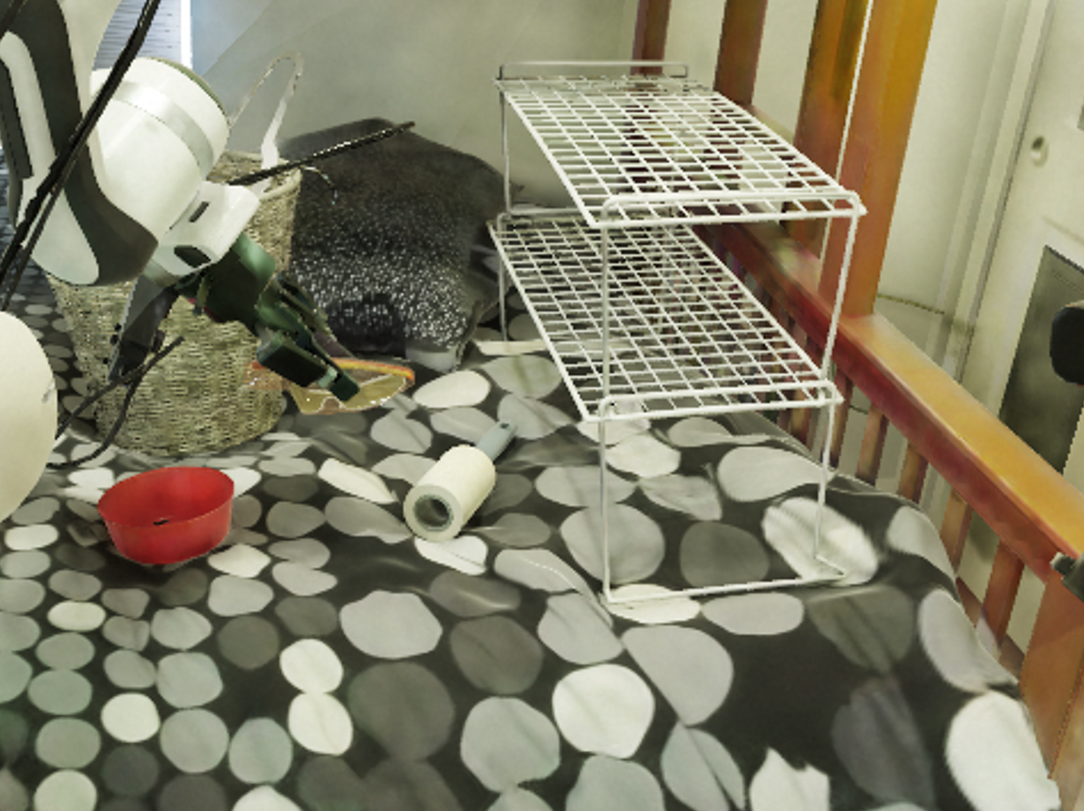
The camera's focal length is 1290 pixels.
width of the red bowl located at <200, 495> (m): 0.12
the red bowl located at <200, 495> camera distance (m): 1.23
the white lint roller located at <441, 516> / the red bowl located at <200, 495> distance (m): 0.23
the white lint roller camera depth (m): 1.27
